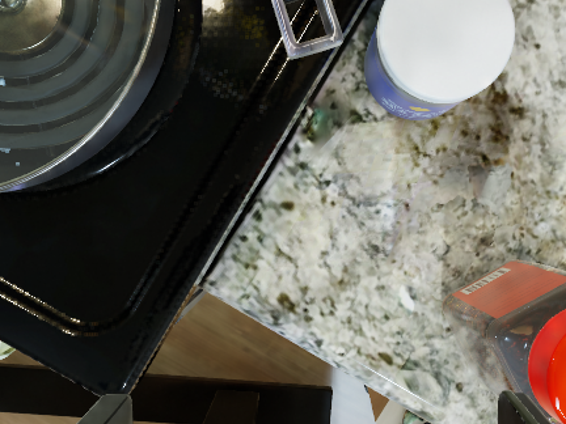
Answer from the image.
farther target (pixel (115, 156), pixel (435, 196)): pixel (435, 196)
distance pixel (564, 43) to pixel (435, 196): 123 mm
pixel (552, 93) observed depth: 383 mm
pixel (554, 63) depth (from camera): 383 mm
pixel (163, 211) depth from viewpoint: 335 mm
